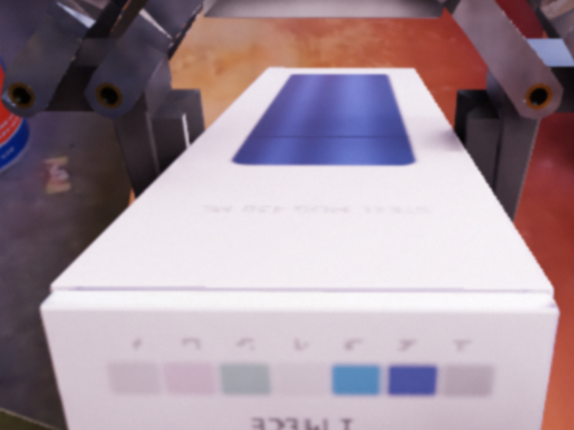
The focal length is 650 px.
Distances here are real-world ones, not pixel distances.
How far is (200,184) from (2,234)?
1.323 m

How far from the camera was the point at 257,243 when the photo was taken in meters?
0.103

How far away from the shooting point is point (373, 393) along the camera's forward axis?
88mm

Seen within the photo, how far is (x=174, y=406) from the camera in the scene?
0.301 ft

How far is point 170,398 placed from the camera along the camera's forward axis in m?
0.091

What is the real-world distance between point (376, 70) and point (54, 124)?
138.4 centimetres

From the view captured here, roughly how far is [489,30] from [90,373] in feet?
0.341

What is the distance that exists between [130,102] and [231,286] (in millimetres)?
79

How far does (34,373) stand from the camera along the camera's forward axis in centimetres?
112.4

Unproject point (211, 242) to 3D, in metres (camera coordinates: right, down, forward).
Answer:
(-0.012, 0.005, 0.105)

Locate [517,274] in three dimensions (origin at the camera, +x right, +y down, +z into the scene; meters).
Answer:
(0.033, 0.008, 0.089)

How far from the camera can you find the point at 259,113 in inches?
8.11

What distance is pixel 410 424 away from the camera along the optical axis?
89mm

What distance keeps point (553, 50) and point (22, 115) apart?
126 mm

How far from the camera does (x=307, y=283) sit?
0.089 meters

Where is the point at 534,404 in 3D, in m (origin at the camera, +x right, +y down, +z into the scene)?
(0.034, 0.026, 0.086)

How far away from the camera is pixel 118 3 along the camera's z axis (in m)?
0.173
